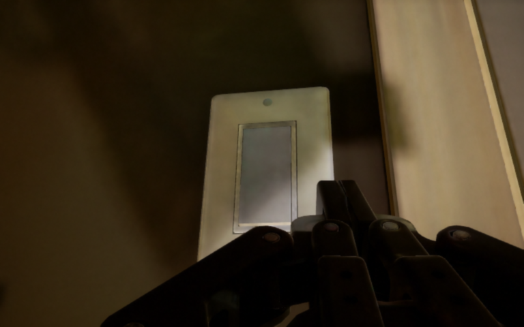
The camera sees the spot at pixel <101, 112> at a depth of 28.2 centimetres.
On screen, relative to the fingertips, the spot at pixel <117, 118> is higher.
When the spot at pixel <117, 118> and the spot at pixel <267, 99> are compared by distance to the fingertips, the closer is the spot at pixel <267, 99>.
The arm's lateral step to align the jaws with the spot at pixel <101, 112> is 13.8 centimetres to the left.
